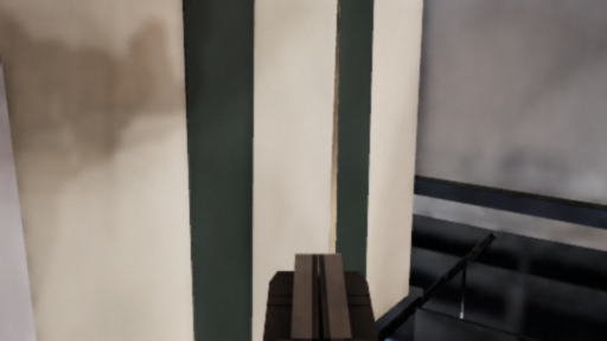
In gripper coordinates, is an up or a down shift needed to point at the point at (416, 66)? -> down
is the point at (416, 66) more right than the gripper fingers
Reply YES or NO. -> YES
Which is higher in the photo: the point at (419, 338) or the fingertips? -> the fingertips
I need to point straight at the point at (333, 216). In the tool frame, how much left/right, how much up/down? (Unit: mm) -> right 15, then down 88
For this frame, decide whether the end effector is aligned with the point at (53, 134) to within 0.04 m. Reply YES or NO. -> NO
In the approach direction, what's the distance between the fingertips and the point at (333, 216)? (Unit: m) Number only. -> 0.18
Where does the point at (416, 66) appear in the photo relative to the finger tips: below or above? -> above
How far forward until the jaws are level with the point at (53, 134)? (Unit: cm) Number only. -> 6
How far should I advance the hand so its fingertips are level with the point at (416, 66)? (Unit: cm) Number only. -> 30
